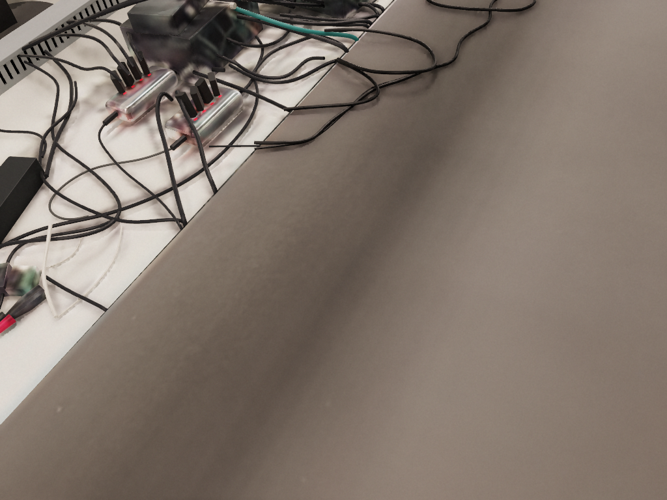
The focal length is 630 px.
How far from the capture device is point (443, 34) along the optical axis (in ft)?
2.772

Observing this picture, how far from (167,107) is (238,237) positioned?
0.917 feet

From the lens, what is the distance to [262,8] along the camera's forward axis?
3.189 feet

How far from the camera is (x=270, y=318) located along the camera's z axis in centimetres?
56.2

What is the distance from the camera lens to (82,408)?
0.521 meters

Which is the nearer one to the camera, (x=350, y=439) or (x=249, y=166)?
(x=350, y=439)

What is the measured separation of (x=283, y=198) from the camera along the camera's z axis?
26.17 inches

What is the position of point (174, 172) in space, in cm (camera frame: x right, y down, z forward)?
(-18.3, -8.9, 72.8)

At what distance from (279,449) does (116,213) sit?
0.336m

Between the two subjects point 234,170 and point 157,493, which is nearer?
point 157,493

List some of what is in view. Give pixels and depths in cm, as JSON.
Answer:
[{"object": "black cable", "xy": [462, 38], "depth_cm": 82.5}]

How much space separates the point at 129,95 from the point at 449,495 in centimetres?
61.7

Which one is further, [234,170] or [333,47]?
[333,47]

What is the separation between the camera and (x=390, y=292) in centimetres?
56.5

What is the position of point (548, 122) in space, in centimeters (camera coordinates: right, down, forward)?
(23.7, -14.1, 69.9)

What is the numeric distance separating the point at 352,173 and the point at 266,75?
24.8cm

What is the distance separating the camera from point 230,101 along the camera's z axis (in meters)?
0.774

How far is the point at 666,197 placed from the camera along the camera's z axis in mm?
604
